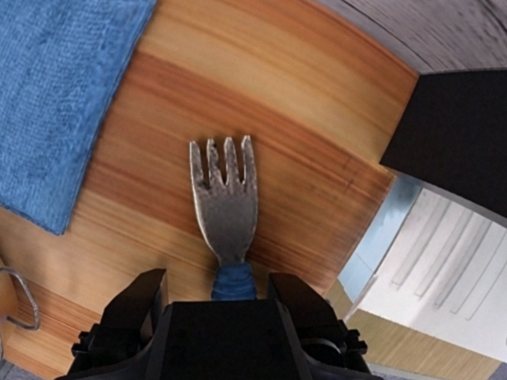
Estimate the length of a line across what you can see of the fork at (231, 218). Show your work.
Physical size ~ 2.4 cm
Endpoints: (197, 222), (257, 216)
Size in pixels = sqrt((257 - 197)**2 + (222 - 216)**2) = 60 px
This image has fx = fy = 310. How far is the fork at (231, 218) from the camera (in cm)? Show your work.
Depth = focal length * physical size / size in pixels = 310 * 2.4 / 60 = 12.4 cm
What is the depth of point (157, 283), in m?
0.116
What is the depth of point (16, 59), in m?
0.098
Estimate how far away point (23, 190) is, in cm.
11.8
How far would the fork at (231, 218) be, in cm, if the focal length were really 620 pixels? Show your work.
Depth = focal length * physical size / size in pixels = 620 * 2.4 / 60 = 24.8 cm
